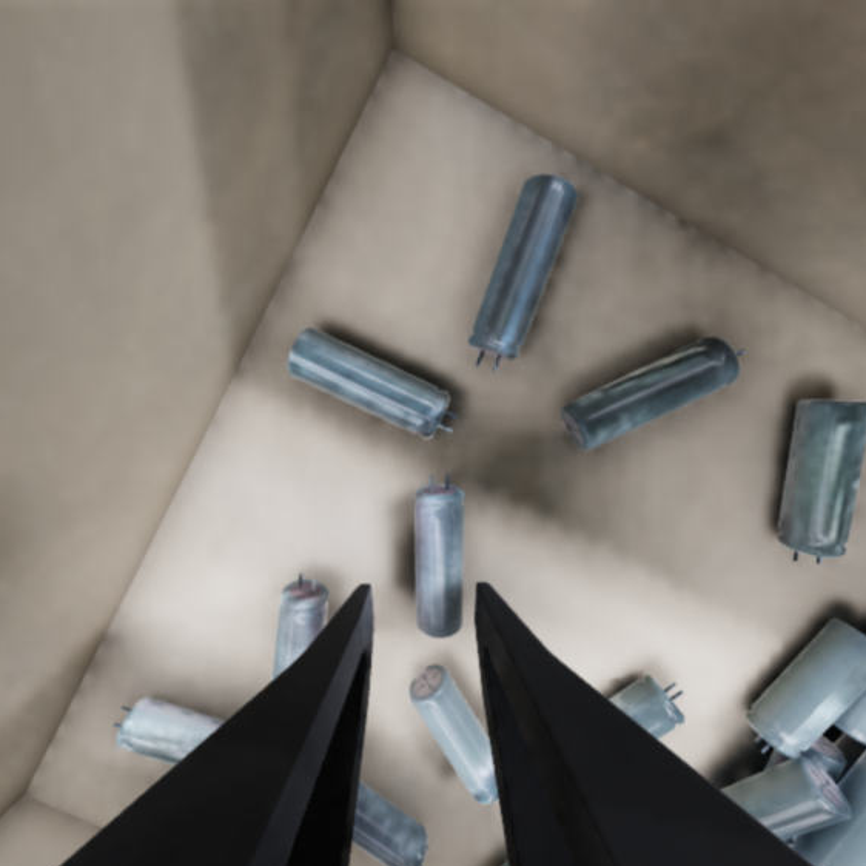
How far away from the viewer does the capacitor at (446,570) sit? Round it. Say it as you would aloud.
Four inches.
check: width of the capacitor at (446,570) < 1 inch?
Yep.
